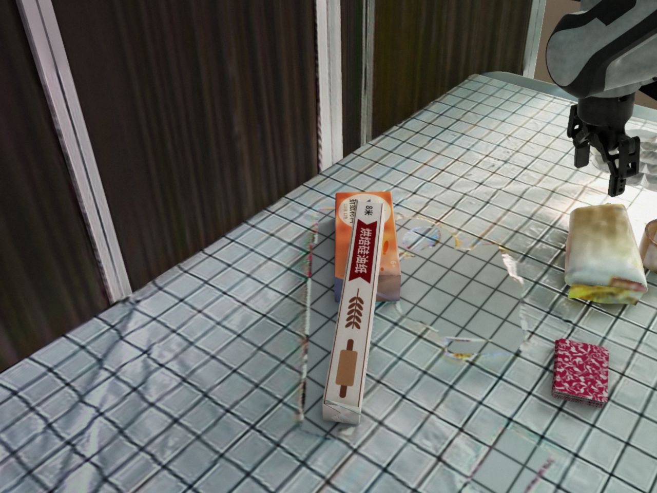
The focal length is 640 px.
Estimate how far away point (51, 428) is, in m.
0.749
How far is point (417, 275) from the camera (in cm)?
94.7
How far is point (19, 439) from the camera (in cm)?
73.8
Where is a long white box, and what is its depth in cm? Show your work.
Pixel: (363, 266)
Endpoints: (338, 310), (373, 314)
Apparent size = √((373 - 338)² + (314 - 310)²) = 35 px
Actual size ≈ 4.5 cm
Distance from the camera = focal length · actual size / apparent size = 640 · 4.5 / 35 = 82.3 cm
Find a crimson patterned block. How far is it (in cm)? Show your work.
Pixel: (582, 363)
Endpoints: (555, 368), (608, 372)
Apparent size = √((608 - 555)² + (372 - 368)²) = 53 px
Actual size ≈ 6.1 cm
Distance from the camera = focal length · actual size / apparent size = 640 · 6.1 / 53 = 73.7 cm
